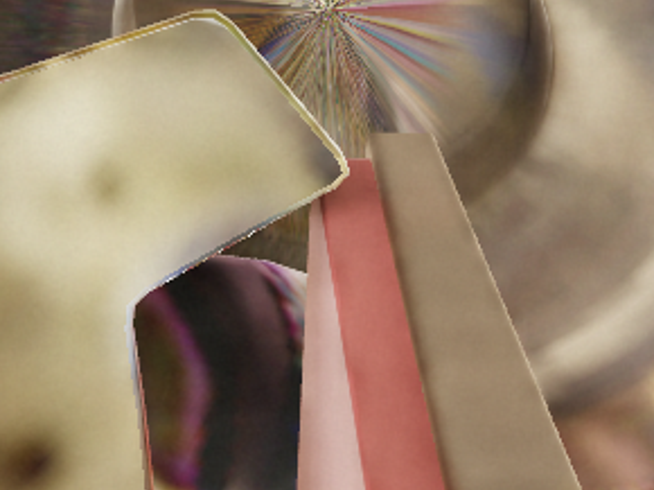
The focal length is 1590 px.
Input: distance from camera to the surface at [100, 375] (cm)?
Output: From where the picture was taken, the surface at [100, 375] is about 8.0 cm away.
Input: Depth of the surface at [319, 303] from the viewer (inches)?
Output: From where the picture was taken, the surface at [319, 303] is about 3.2 in away.
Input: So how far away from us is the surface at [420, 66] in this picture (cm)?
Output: The estimated depth of the surface at [420, 66] from the camera is 16.3 cm.
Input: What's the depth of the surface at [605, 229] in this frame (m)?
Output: From the lens, the surface at [605, 229] is about 0.165 m away.
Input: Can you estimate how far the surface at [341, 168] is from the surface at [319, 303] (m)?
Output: Measured point to point, the surface at [319, 303] and the surface at [341, 168] are 0.007 m apart.
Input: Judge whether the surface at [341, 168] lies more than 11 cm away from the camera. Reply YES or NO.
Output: NO
